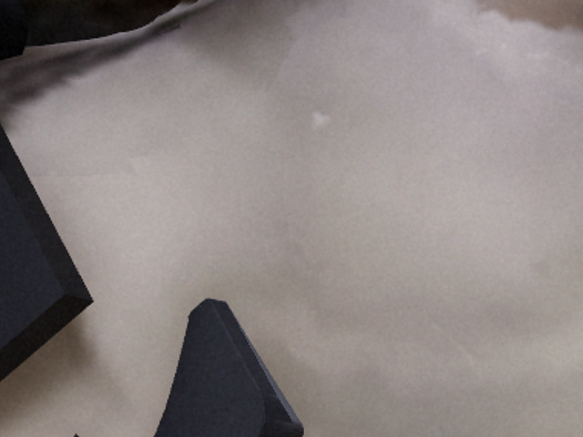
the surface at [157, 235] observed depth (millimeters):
414
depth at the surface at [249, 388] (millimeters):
408
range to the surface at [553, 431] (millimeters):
458
